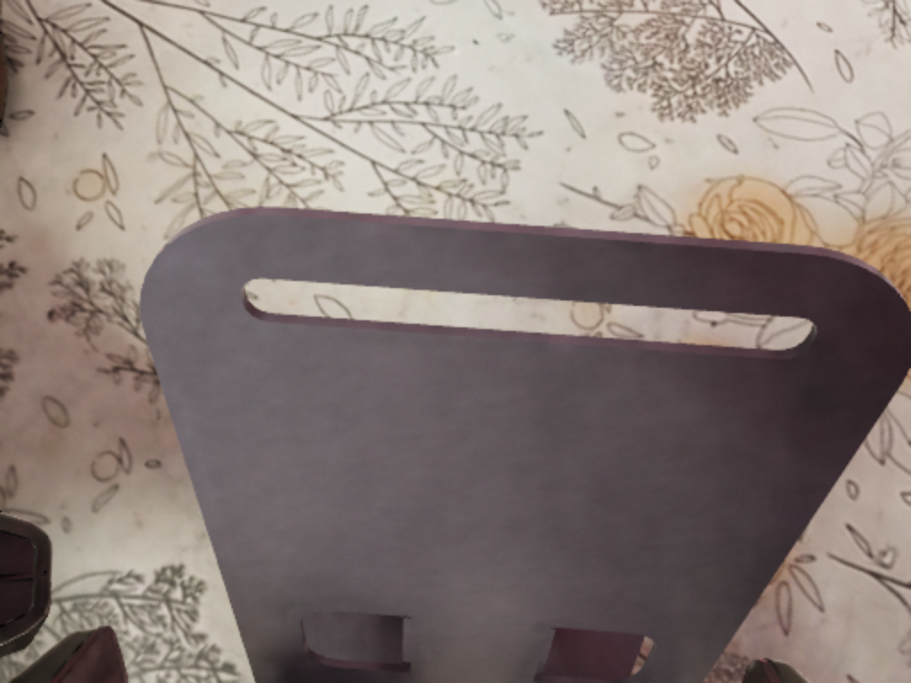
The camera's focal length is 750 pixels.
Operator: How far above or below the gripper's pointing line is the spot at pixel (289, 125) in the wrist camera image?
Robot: 4.5 cm up.
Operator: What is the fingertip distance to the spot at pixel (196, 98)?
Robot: Something like 14.4 cm.
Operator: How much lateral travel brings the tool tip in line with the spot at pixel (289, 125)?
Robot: 3.8 cm to the left, roughly.
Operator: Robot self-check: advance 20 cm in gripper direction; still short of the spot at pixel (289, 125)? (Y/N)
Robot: N.
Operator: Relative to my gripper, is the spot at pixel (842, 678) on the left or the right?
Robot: Right for the spot at pixel (842, 678).
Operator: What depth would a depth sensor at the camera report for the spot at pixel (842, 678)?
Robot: Approximately 15.5 cm.
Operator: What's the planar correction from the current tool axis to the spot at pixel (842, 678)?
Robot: It's 8.2 cm to the right and 5.0 cm down in the gripper's frame.
